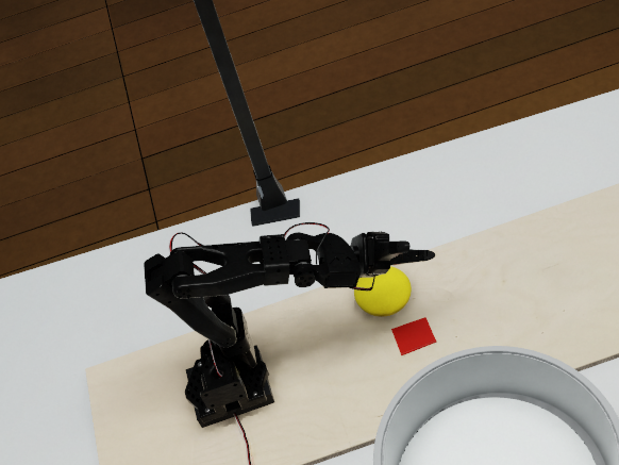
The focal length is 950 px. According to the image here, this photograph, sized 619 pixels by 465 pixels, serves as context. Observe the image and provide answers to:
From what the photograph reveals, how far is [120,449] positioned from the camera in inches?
48.46

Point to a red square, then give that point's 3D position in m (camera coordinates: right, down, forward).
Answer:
(405,333), at (0.127, 0.133, 1.254)

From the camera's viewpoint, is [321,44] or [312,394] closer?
[312,394]

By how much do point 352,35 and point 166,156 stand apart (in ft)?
2.122

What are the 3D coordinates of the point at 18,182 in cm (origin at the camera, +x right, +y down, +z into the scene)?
(-80.7, -13.9, 263.9)

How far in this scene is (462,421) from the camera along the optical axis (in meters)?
1.010

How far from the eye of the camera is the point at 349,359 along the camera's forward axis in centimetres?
124.8

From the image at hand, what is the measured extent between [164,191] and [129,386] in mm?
1272

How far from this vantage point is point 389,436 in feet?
3.098

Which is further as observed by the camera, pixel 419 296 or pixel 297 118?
pixel 297 118

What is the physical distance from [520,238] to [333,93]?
1383 mm

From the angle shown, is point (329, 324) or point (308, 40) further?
point (308, 40)

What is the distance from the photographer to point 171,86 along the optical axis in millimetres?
2761

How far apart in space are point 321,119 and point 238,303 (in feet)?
4.212

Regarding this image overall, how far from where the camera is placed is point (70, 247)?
8.050ft

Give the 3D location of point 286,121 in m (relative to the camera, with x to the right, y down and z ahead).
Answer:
(-0.062, -0.300, 2.583)

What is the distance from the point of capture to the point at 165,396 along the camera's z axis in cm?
126.7

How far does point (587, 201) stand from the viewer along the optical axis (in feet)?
4.359
